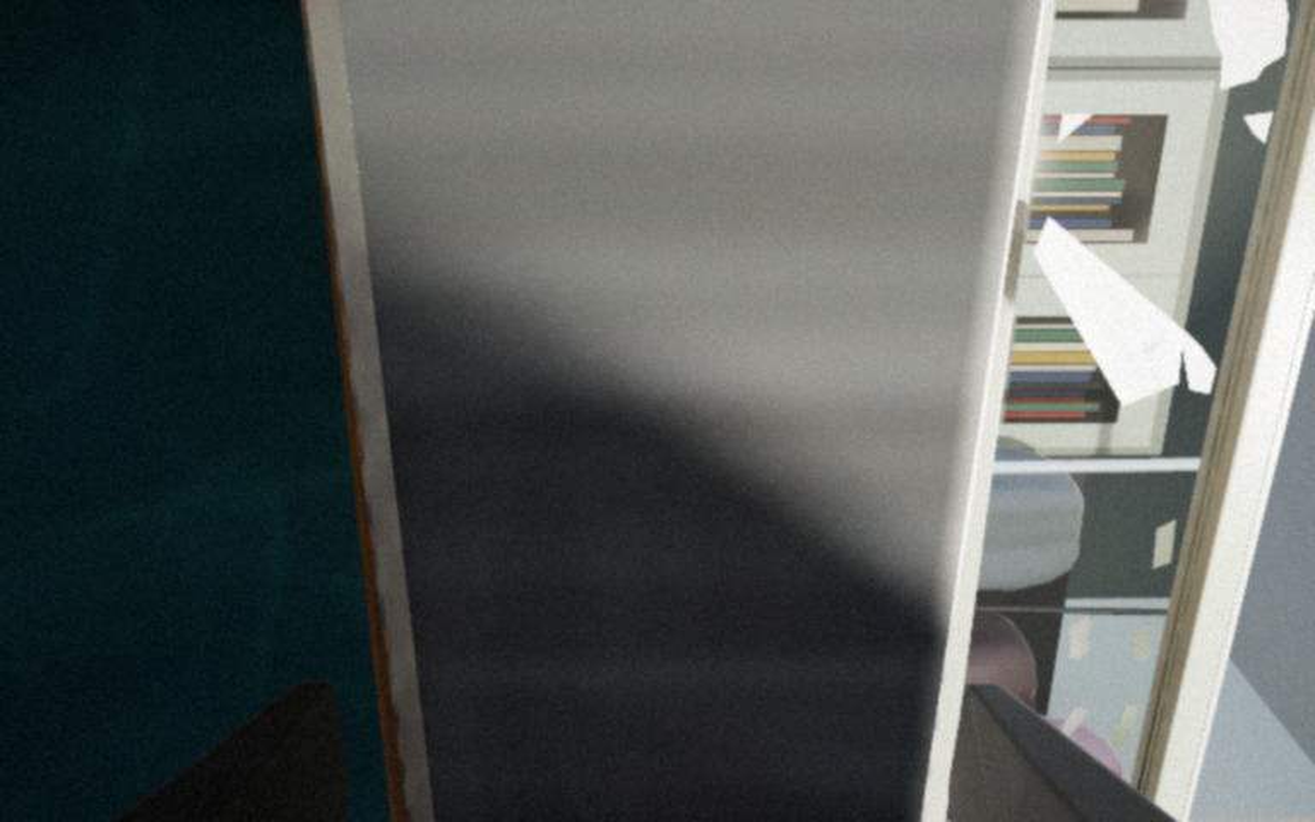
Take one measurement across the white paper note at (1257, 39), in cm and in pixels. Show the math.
Physical size ≈ 4.2 cm
Opposite edges: (1217, 45), (1285, 36)
Size in the image = √((1285 − 1217)² + (45 − 36)²) = 69 px
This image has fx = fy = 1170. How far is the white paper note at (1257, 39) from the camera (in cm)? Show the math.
Distance = focal length × physical size / size in the image = 1170 × 4.2 / 69 = 71.2 cm
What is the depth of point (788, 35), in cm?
3.7
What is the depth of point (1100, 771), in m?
0.086
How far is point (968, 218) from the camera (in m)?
0.039
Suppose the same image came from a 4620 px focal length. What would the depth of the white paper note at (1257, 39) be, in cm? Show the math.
Distance = focal length × physical size / size in the image = 4620 × 4.2 / 69 = 281.2 cm
